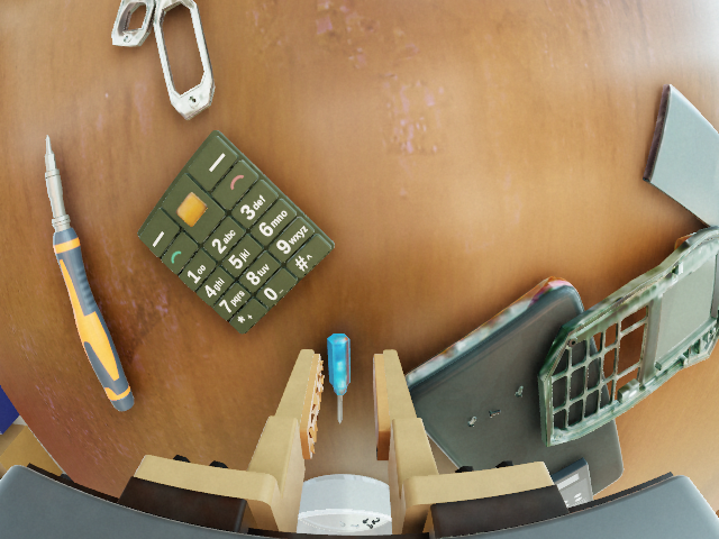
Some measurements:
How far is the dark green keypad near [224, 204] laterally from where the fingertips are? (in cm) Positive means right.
-3.8
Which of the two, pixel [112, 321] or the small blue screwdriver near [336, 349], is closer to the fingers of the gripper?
small blue screwdriver near [336, 349]
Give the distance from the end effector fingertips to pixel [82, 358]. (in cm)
13.0
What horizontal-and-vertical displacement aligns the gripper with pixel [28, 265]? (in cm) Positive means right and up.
-14.8, 3.2
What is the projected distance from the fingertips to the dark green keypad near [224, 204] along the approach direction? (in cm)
0.9
